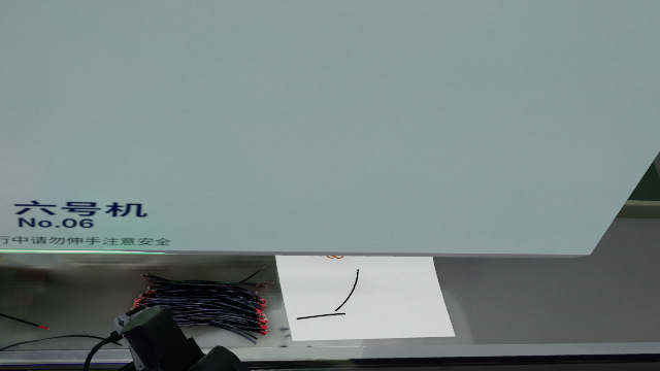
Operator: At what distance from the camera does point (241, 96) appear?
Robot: 1.10 m
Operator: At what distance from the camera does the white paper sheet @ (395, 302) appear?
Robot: 1.76 m
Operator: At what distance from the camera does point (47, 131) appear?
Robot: 1.10 m
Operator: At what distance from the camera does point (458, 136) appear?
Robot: 1.20 m
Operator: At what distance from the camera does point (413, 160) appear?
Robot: 1.23 m
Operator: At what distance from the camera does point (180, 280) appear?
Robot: 1.69 m
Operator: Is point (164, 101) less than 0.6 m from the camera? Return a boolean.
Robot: false
